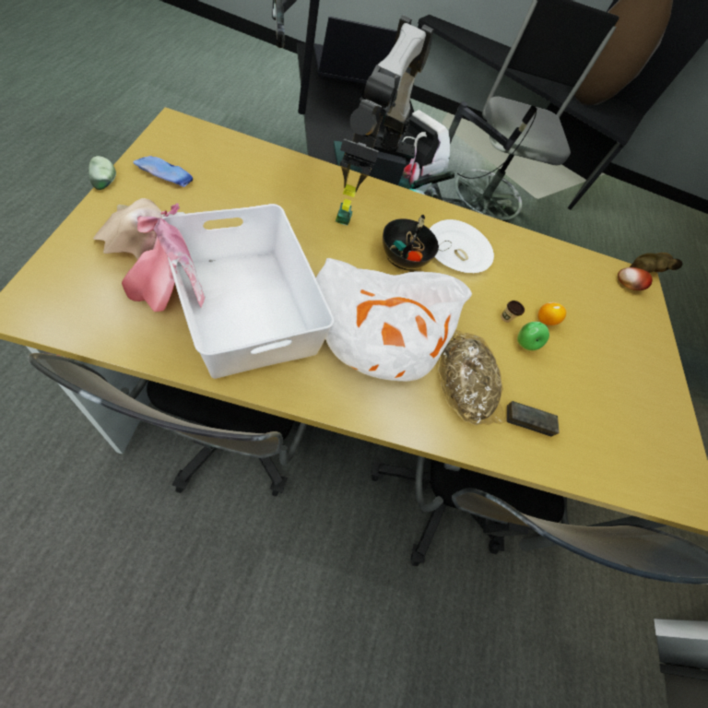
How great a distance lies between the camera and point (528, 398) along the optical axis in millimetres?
1105

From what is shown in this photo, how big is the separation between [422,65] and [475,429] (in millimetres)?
1006

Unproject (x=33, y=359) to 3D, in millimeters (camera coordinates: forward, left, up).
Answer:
(717, 552, -9)

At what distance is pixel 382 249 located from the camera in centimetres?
126.2

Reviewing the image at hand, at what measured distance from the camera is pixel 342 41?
1.78 m

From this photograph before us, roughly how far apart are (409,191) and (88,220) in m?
0.97

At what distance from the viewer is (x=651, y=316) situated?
1389 mm

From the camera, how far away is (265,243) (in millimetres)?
1119

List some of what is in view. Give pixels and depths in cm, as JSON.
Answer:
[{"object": "white plate", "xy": [468, 241], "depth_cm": 137.0}, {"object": "chair", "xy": [550, 29], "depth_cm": 211.8}, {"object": "white bag", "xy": [411, 312], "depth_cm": 96.9}, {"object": "white plastic bin", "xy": [260, 320], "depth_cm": 103.8}, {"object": "dark grey long box", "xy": [525, 418], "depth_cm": 103.3}]

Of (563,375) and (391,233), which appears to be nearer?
(563,375)

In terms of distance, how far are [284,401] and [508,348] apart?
0.65 meters

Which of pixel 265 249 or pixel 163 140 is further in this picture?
pixel 163 140

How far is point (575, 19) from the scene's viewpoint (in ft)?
6.81

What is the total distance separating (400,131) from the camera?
142.6cm

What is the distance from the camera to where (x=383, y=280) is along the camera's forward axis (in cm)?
113.8

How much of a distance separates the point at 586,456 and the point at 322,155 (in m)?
1.40

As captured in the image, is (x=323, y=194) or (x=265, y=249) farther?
(x=323, y=194)

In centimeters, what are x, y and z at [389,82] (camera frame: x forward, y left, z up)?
(100.2, -8.5, 65.3)
